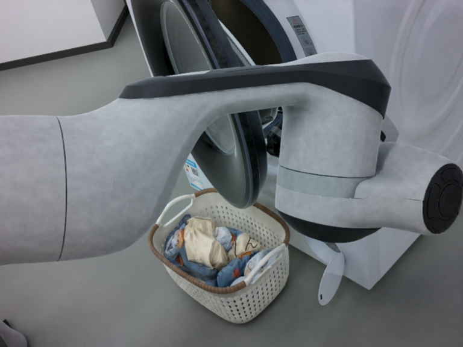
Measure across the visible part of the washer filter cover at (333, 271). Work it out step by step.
Real span ≈ 10.8 cm
Edges: (322, 305), (340, 253)
Span in the image = √((340 - 322)² + (305 - 253)²) = 55 px
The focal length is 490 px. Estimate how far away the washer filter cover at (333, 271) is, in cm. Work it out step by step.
Depth = focal length × real span / span in the image = 490 × 10.8 / 55 = 96.2 cm
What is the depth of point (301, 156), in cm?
45.2
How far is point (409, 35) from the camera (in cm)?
74.9
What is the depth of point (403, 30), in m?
0.731
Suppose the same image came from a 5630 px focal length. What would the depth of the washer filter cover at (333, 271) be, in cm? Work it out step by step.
Depth = focal length × real span / span in the image = 5630 × 10.8 / 55 = 1105.5 cm
